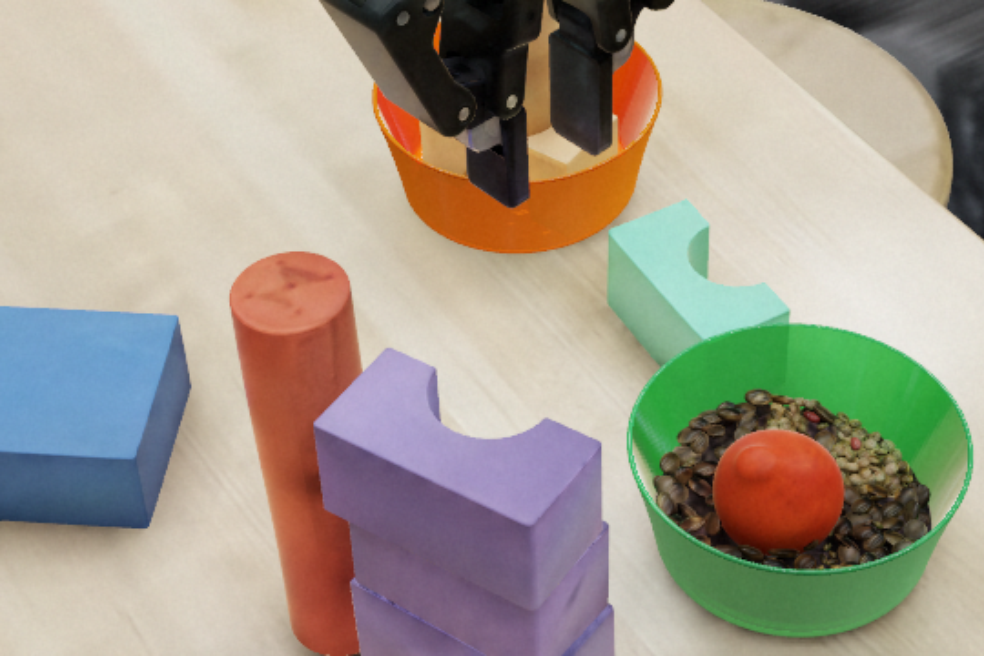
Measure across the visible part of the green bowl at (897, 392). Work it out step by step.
True size ≈ 12.0 cm
Edges: (637, 398), (934, 546)
Apparent size = √((934 − 637)² + (546 − 398)²) = 332 px
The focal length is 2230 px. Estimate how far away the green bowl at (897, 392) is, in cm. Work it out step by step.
Depth = focal length × true size / apparent size = 2230 × 12.0 / 332 = 80.6 cm
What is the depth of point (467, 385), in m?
0.864
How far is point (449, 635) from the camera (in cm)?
68.1
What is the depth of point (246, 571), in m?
0.797
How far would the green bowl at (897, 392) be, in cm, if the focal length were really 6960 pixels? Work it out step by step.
Depth = focal length × true size / apparent size = 6960 × 12.0 / 332 = 251.6 cm
